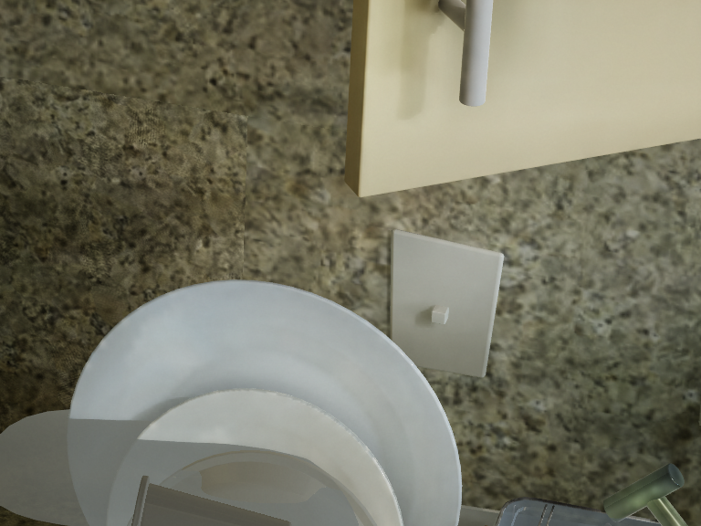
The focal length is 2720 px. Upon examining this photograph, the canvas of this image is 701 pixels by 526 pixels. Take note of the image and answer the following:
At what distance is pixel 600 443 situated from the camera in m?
1.950

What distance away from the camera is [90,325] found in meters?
2.014

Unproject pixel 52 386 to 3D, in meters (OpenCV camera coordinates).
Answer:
(-0.225, 0.093, 2.050)

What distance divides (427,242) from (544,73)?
2.037ft

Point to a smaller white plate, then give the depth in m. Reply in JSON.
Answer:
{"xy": [329, 440], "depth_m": 1.766}

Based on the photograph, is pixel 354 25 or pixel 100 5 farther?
pixel 100 5

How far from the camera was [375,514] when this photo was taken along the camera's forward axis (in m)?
1.768

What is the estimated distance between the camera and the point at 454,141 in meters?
1.285

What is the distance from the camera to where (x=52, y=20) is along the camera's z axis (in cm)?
189.9

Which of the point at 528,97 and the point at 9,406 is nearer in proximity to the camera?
the point at 528,97

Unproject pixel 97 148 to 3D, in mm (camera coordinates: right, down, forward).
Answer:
(-181, -82, 1940)

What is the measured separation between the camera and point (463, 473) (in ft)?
6.537

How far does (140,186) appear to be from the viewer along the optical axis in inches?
76.61

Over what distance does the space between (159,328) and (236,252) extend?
0.186 meters

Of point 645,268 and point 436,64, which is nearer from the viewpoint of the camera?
point 436,64

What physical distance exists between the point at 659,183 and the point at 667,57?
53.0cm

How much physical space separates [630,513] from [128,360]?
0.349m

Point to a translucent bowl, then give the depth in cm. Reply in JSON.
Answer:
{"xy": [273, 468], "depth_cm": 175.1}

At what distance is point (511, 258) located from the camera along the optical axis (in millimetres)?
1896
